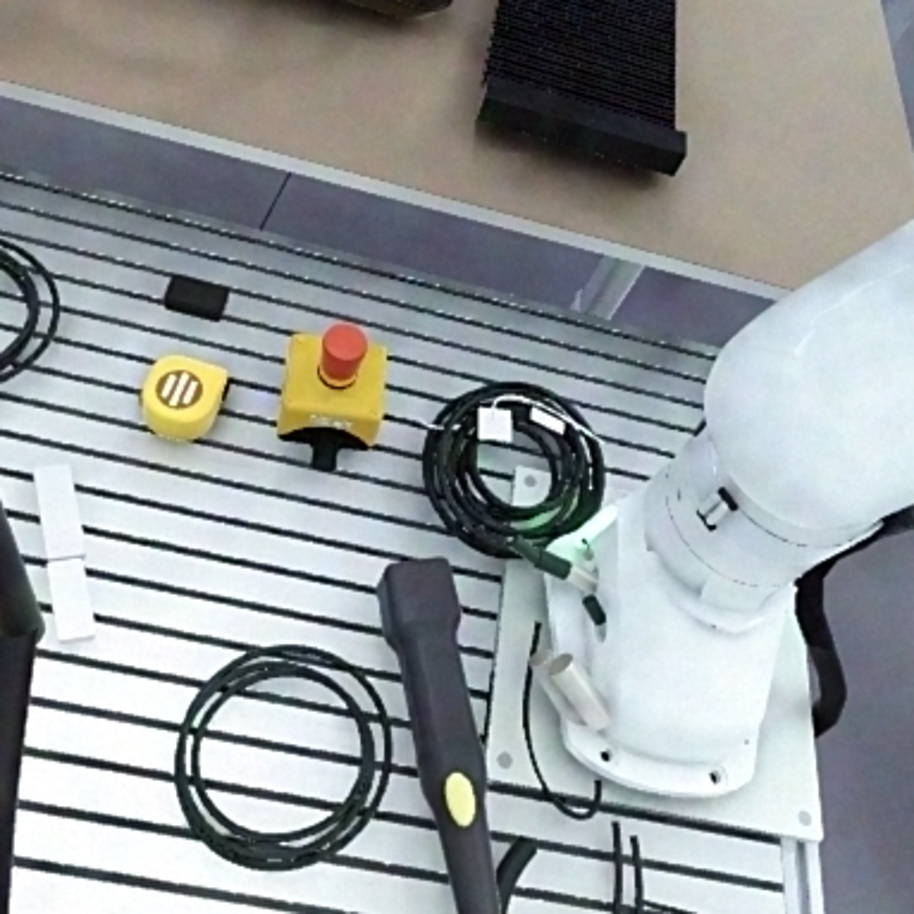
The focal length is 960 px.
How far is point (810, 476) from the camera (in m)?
0.403
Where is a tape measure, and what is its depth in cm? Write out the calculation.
Position in the image: (175, 387)
Edge pixels: (162, 436), (199, 363)
Apparent size = √((199 − 162)² + (436 − 363)²) = 82 px
Real size ≈ 6.2 cm
Depth = focal length × real size ÷ apparent size = 960 × 6.2 ÷ 82 = 72.6 cm
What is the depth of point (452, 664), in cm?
65.7
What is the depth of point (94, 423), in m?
0.737
